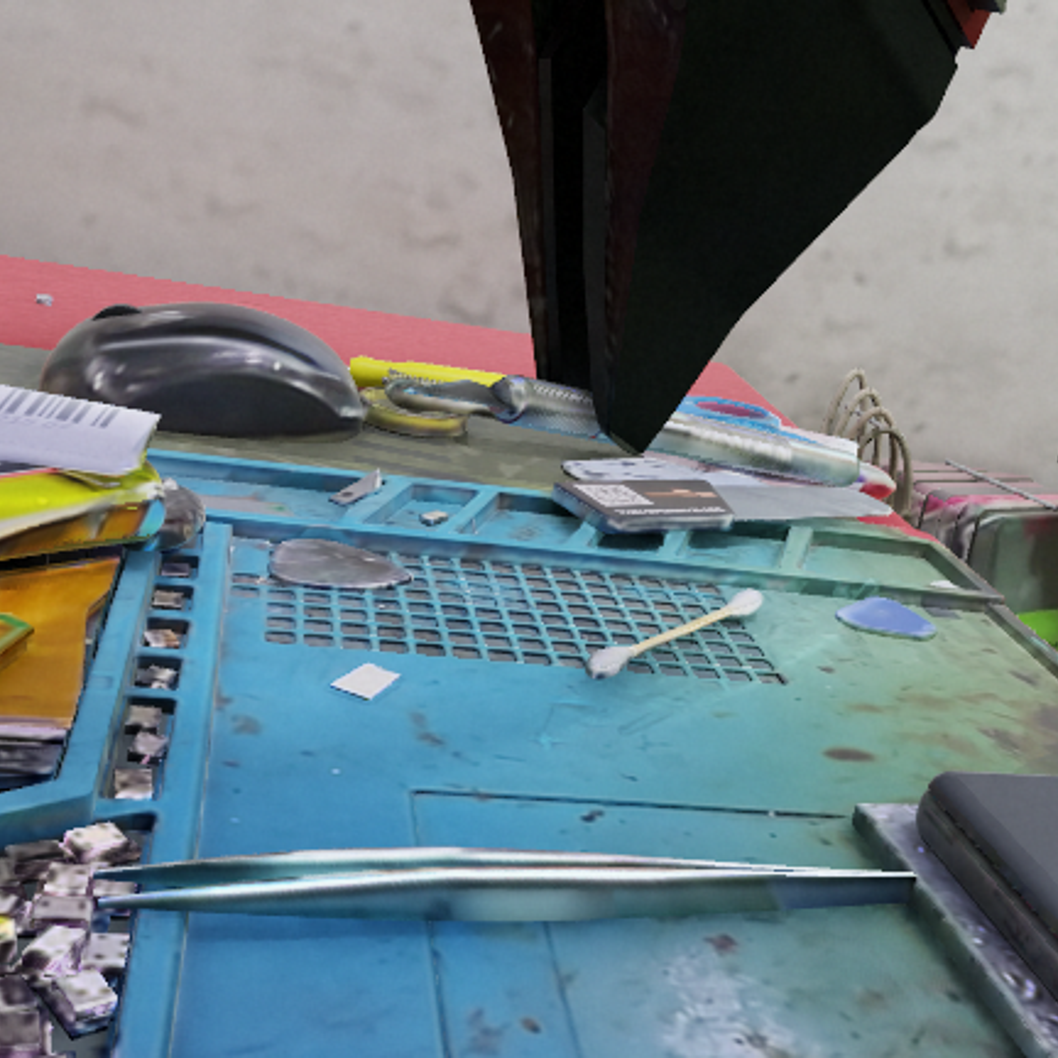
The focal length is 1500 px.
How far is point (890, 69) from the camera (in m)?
0.23
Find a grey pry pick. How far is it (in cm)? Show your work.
Location: (314, 562)
Edge pixels: (269, 560), (411, 572)
Size in pixels = sqrt((411 - 269)**2 + (572 - 560)**2) = 143 px
Real size ~ 3.3 cm
Distance from the camera = focal length * real size / size in pixels = 1500 * 3.3 / 143 = 34.6 cm
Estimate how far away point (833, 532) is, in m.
0.46
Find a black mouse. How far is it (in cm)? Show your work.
Location: (170, 371)
Edge pixels: (49, 353), (354, 383)
Size in pixels = sqrt((354 - 49)**2 + (383 - 353)**2) = 306 px
Real size ~ 8.9 cm
Distance from the camera = focal length * real size / size in pixels = 1500 * 8.9 / 306 = 43.6 cm
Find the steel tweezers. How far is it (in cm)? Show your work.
Location: (591, 890)
Edge pixels: (135, 884), (915, 884)
Size in pixels = 915 - 135 = 780 px
Real size ~ 12.5 cm
Distance from the camera = focal length * real size / size in pixels = 1500 * 12.5 / 780 = 24.0 cm
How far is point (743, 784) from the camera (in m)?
0.29
